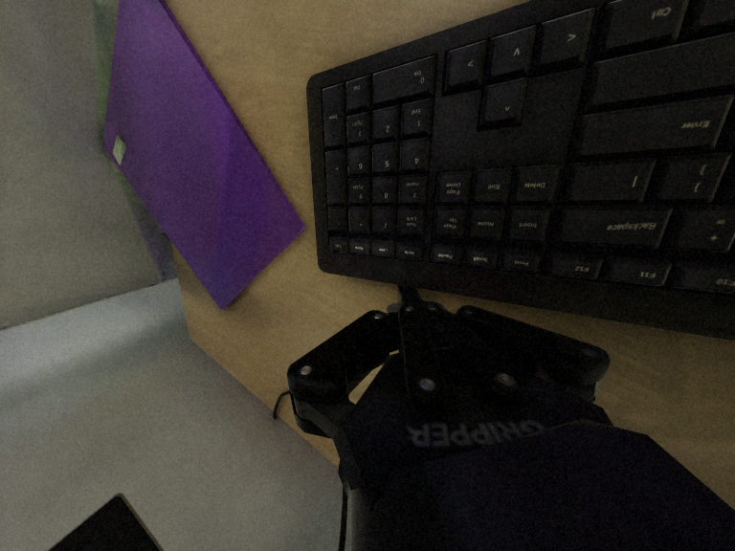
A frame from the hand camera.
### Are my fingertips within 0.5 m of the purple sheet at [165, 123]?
yes

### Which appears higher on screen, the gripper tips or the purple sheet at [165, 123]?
the purple sheet at [165, 123]

